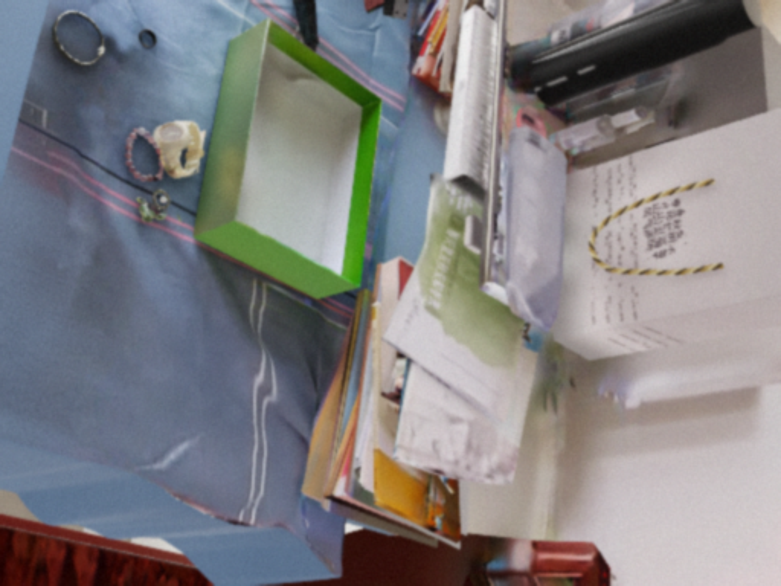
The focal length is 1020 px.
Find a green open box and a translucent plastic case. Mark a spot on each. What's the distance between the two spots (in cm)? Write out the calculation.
Green open box: pixel (295, 171), depth: about 131.2 cm
Translucent plastic case: pixel (534, 186), depth: about 120.4 cm
Difference across the image: about 29.4 cm
Depth difference = 131.2 - 120.4 = 10.8 cm
Distance = sqrt(difference across the image^2 + depth difference^2) = sqrt(29.4^2 + 10.8^2) = 31.3 cm
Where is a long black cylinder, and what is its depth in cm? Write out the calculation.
Pixel: (603, 66)
Opposite edges: (634, 13), (655, 68)
Size in pixels = sqrt((655 - 634)^2 + (68 - 13)^2) = 59 px
Actual size: about 7.1 cm
Depth = focal length * actual size / size in pixels = 1020 * 7.1 / 59 = 122.7 cm
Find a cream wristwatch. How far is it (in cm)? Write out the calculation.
Pixel: (167, 133)
Opposite edges: (175, 122), (193, 175)
Size in pixels = sqrt((193 - 175)^2 + (175 - 122)^2) = 56 px
Actual size: about 6.3 cm
Depth = focal length * actual size / size in pixels = 1020 * 6.3 / 56 = 114.8 cm
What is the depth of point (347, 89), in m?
1.343
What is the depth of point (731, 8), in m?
1.153
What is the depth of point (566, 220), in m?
1.284
